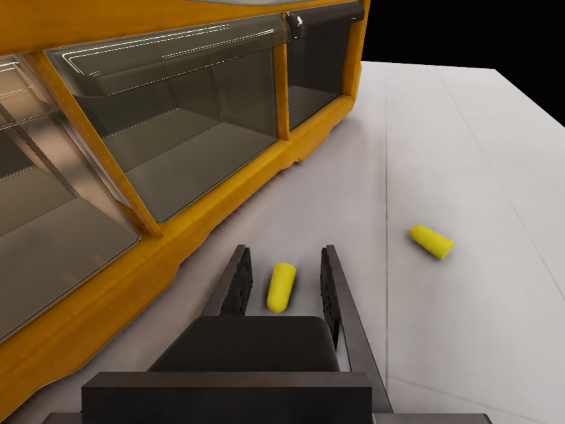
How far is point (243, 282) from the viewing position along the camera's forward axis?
4.24 inches

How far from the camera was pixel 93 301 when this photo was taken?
104 millimetres

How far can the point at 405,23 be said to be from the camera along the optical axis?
102.7 cm

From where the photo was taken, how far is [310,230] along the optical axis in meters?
0.156

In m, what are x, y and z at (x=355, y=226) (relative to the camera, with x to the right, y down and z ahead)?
(0.052, 0.010, 0.156)

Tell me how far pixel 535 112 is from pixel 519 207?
22.2 centimetres

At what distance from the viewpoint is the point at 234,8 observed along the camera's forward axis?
0.108m

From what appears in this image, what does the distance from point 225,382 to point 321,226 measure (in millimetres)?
140

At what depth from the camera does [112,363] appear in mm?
109

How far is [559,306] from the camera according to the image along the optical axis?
0.110 metres

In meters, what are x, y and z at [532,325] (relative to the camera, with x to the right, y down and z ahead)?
(0.124, 0.056, 0.105)

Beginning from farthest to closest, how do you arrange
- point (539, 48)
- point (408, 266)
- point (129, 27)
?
point (539, 48), point (408, 266), point (129, 27)

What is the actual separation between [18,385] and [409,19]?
148.3cm

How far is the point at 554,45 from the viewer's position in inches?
37.06

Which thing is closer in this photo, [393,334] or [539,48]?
[393,334]

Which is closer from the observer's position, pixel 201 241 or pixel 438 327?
pixel 438 327

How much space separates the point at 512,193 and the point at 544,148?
105mm
